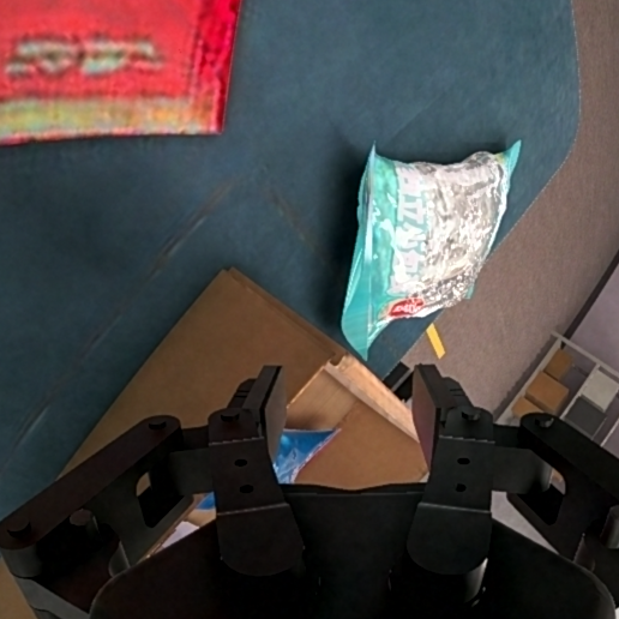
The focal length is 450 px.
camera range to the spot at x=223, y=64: 210 mm
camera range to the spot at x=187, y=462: 107 mm
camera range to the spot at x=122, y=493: 86 mm
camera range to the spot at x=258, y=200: 278 mm
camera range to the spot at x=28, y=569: 61 mm
